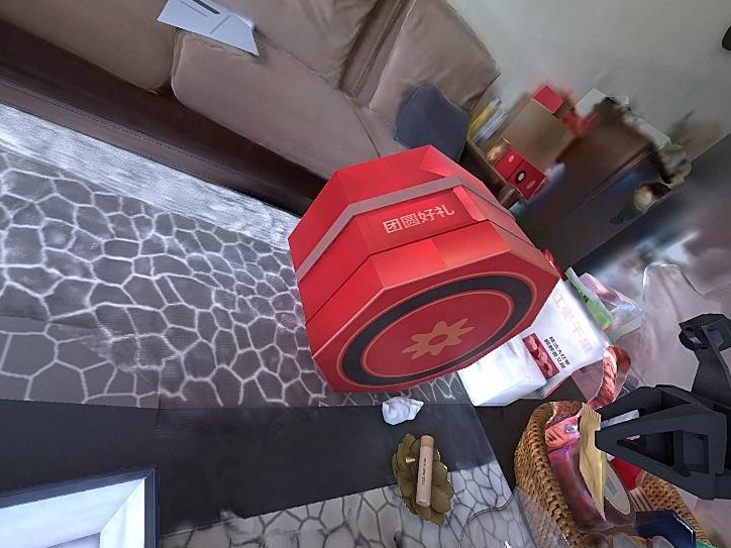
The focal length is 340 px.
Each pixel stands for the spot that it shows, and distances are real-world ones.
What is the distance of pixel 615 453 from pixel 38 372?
1.481 feet

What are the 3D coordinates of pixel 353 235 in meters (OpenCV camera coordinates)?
(-0.010, -0.035, 0.307)

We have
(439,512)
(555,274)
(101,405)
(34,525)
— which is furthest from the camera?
(439,512)

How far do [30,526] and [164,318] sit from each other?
0.19 metres

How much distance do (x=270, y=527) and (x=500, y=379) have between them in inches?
15.05

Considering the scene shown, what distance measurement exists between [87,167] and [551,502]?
0.67 metres

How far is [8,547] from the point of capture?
0.17 metres

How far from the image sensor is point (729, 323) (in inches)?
10.75

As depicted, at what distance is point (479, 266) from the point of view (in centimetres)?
27.5

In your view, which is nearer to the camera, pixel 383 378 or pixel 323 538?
pixel 323 538

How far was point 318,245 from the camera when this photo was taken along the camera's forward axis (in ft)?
1.13

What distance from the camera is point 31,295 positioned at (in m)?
0.28

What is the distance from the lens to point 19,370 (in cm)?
24.4

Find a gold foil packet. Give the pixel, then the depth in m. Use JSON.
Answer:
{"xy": [590, 422], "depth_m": 0.292}

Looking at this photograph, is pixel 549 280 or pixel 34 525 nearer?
pixel 34 525

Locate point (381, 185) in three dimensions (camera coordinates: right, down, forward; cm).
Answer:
(1.6, -8.8, 33.4)

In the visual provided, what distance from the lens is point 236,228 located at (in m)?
0.48

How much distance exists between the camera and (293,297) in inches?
18.13

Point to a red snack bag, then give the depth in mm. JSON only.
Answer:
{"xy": [612, 367], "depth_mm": 478}

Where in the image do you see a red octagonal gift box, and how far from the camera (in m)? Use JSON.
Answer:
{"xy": [329, 304], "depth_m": 0.311}

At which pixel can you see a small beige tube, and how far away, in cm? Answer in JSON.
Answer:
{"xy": [426, 476], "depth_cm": 36.9}
